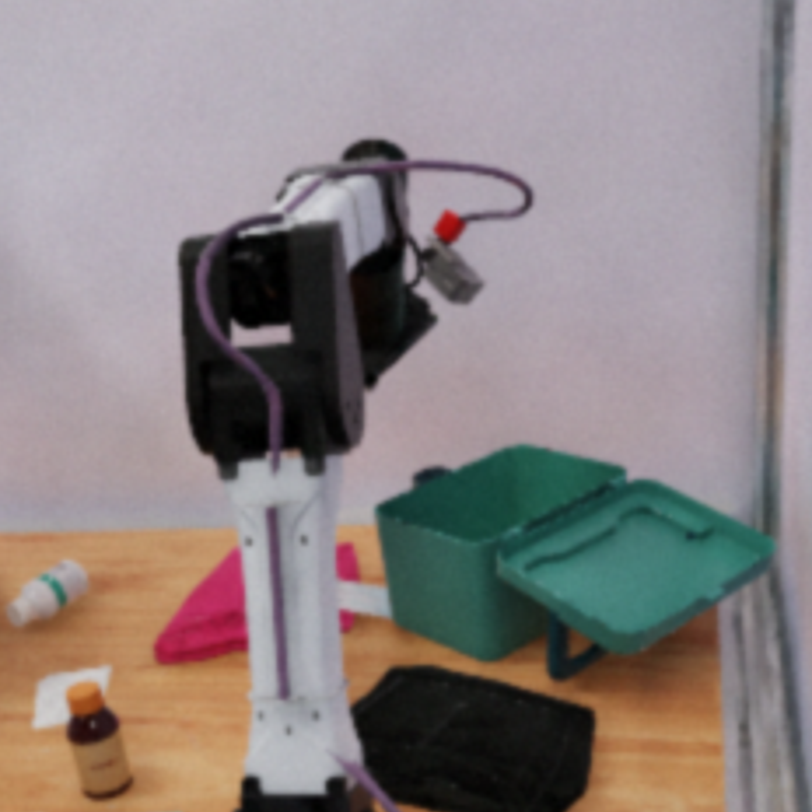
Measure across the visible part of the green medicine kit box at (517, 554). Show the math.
Real span ≈ 32.0 cm
Opposite edges: (374, 515), (709, 606)
Span in the image = √((709 − 374)² + (606 − 515)²) = 347 px
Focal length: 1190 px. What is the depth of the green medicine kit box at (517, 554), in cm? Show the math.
Depth = focal length × real span ÷ span in the image = 1190 × 32.0 ÷ 347 = 109.7 cm
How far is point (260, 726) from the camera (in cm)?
69.1
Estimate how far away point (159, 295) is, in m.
1.420
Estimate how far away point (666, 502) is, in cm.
112.7
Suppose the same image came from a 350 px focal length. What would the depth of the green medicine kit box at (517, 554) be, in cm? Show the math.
Depth = focal length × real span ÷ span in the image = 350 × 32.0 ÷ 347 = 32.3 cm
